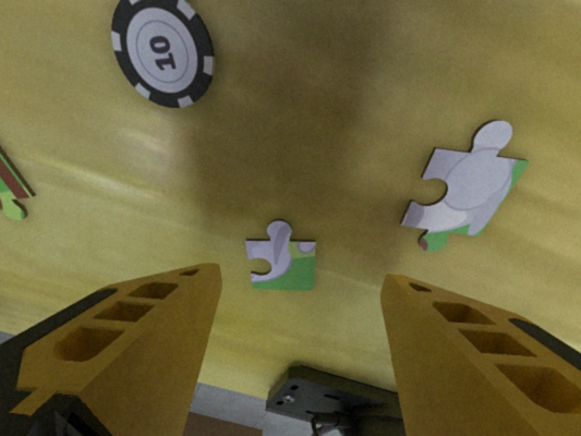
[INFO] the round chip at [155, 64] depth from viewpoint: 4 inches
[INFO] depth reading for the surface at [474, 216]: 5 inches
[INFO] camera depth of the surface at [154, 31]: 4 inches
